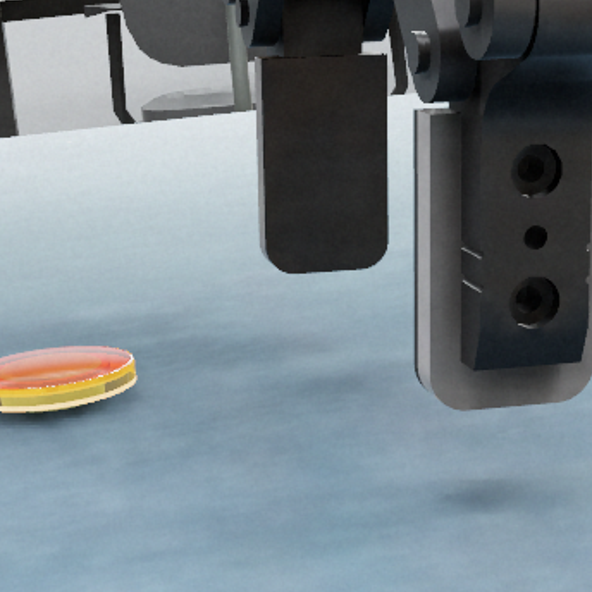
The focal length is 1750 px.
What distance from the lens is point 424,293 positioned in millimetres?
220

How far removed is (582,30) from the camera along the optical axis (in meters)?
0.190

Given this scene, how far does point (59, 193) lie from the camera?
55.7 cm

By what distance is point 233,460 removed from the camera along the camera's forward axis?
25.9 centimetres

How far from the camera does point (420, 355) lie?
22.3 centimetres

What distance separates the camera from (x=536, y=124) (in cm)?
20.9

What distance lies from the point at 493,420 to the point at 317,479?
3.4 centimetres

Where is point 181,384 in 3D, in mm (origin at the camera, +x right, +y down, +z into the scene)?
(-20, 15, 306)

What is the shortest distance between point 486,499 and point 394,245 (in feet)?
0.617

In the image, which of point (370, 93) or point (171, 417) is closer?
point (171, 417)

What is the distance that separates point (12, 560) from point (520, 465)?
0.235 ft

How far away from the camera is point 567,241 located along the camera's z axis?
8.39 inches

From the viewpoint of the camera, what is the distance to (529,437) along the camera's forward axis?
0.257m

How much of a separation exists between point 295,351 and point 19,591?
11.6 centimetres

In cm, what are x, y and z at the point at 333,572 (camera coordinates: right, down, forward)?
(0.4, 3.3, 21.1)

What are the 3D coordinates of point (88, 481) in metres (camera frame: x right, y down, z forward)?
(-0.030, 0.027, 0.256)

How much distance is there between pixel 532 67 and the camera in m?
0.197

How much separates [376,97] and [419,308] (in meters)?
0.091

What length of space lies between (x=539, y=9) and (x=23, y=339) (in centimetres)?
18.8
